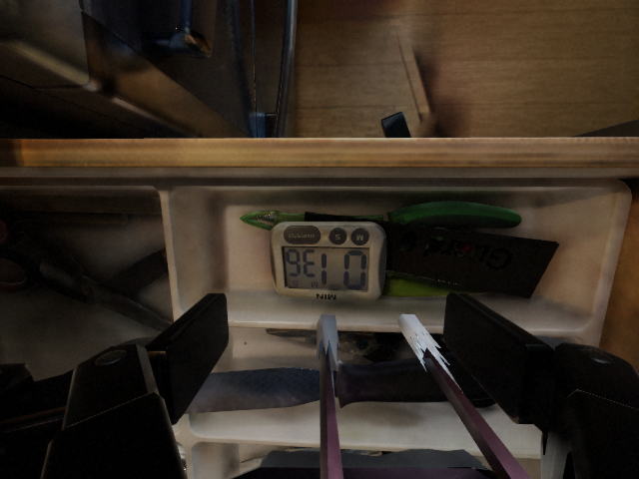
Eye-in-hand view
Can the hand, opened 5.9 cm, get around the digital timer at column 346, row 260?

No

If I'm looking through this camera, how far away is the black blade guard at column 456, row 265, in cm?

18.2 cm

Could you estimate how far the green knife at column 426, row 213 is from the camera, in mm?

178 mm

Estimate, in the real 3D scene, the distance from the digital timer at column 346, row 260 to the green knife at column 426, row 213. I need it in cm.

6.7 cm

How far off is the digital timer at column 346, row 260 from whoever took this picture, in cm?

17.8 cm

